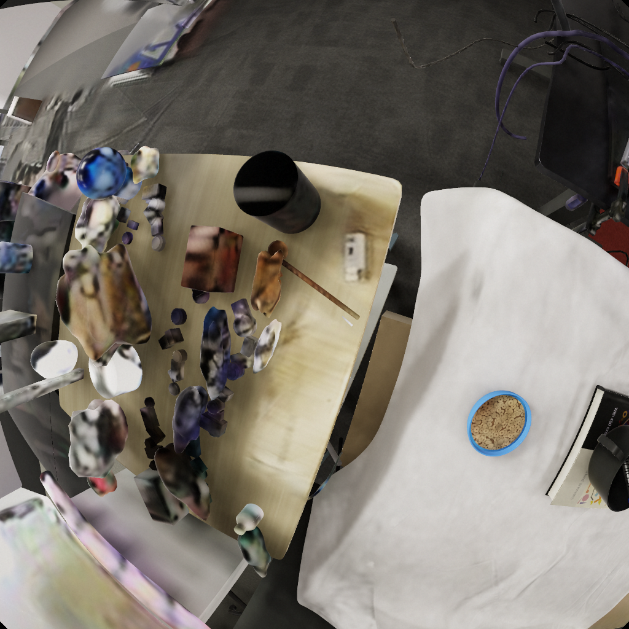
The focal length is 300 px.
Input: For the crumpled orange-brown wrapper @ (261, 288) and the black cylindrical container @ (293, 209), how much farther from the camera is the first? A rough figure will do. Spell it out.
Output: six centimetres
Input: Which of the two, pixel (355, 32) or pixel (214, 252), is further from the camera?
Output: pixel (355, 32)
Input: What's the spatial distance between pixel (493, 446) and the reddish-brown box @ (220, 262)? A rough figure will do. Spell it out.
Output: forty-six centimetres
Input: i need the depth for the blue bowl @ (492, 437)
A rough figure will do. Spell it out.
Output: thirty-six centimetres
